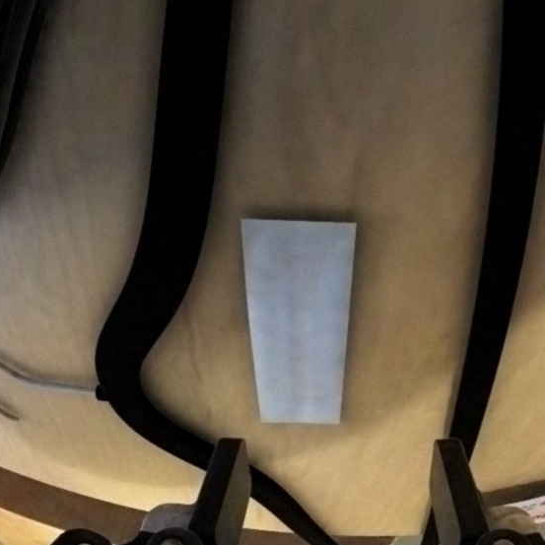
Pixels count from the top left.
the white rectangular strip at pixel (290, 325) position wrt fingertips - 1 centimetre left, 3 centimetres up and 2 centimetres forward.
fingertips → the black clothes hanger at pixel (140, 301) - 7 centimetres.
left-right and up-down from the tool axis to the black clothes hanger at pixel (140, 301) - The in-plane displacement from the gripper axis to the black clothes hanger at pixel (140, 301) amounts to 6 centimetres left and 4 centimetres up.
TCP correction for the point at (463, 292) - 4 centimetres right and 4 centimetres up.
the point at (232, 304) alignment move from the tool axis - 3 centimetres left and 4 centimetres up.
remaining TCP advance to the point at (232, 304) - 2 centimetres.
